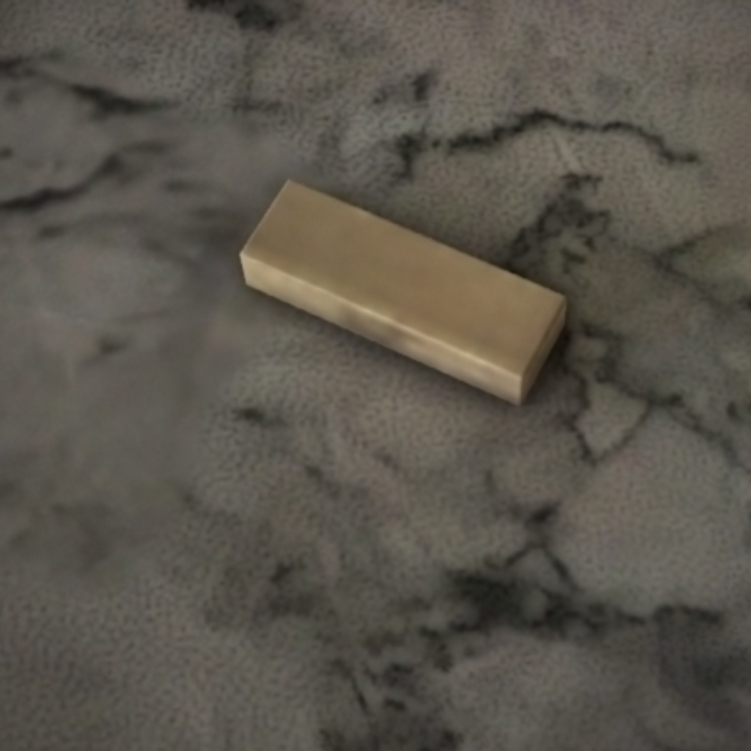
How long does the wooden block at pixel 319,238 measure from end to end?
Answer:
approx. 77 mm
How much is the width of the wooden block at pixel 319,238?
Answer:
approx. 28 mm
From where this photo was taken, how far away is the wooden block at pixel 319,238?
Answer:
approx. 403 mm
